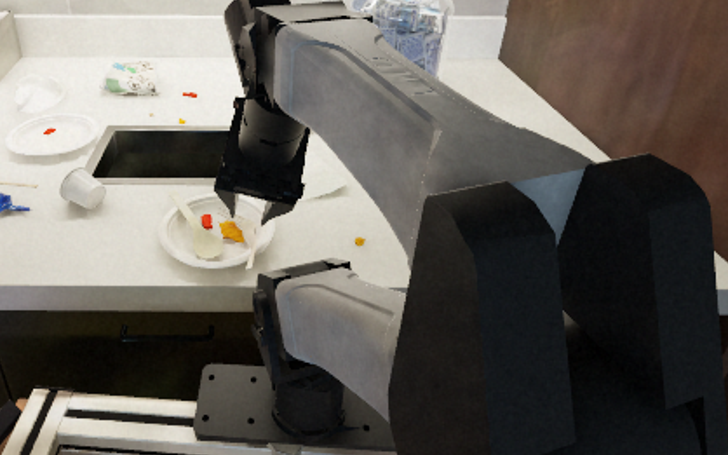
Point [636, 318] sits 202 mm from the camera.
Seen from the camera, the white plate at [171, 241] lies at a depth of 635 mm.
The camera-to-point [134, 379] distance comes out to 718 mm.
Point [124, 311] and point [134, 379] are 128 mm apart.
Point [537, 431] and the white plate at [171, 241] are 543 mm apart.
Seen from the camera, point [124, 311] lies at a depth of 638 mm.
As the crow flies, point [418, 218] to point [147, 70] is 936 mm.
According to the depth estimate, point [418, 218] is 205 mm from the camera.
